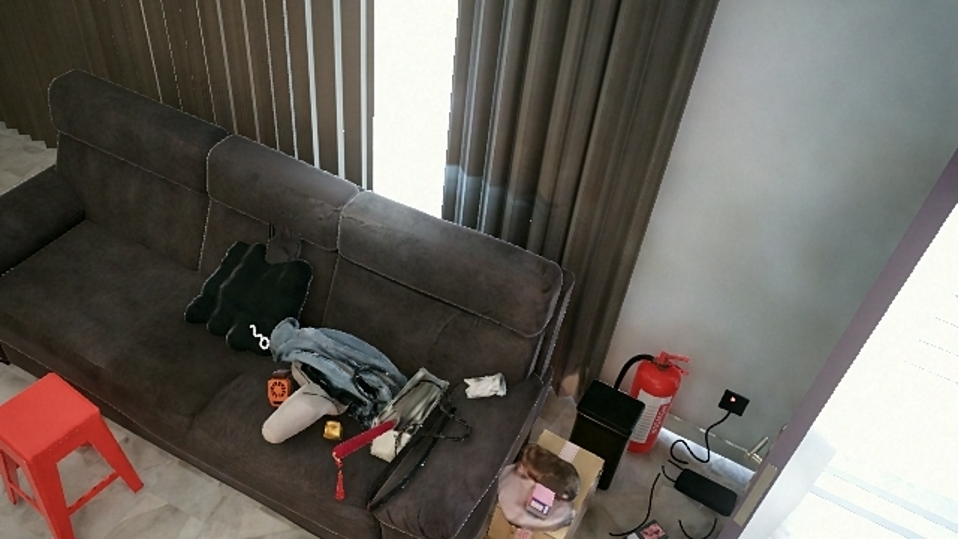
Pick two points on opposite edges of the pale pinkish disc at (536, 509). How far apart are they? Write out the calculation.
True span ≈ 23.3 cm
Edge pixels: (498, 483), (562, 528)
Span in the image = √((562 - 498)² + (528 - 483)²) = 78 px
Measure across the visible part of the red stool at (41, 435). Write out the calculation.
True span ≈ 41.7 cm
Edge pixels: (15, 395), (85, 502)
Span in the image = √((85 - 15)² + (502 - 395)²) = 128 px
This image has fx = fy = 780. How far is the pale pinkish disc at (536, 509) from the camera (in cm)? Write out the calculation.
Depth = focal length · true span / span in the image = 780 · 23.3 / 78 = 233.0 cm
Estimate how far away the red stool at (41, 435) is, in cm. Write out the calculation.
Depth = focal length · true span / span in the image = 780 · 41.7 / 128 = 254.1 cm
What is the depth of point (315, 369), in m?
2.446
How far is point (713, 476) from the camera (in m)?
3.029
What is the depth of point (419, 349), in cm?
263.3
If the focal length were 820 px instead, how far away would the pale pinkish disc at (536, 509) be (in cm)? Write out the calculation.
Depth = focal length · true span / span in the image = 820 · 23.3 / 78 = 244.9 cm
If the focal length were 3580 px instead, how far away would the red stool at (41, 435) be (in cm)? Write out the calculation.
Depth = focal length · true span / span in the image = 3580 · 41.7 / 128 = 1166.3 cm
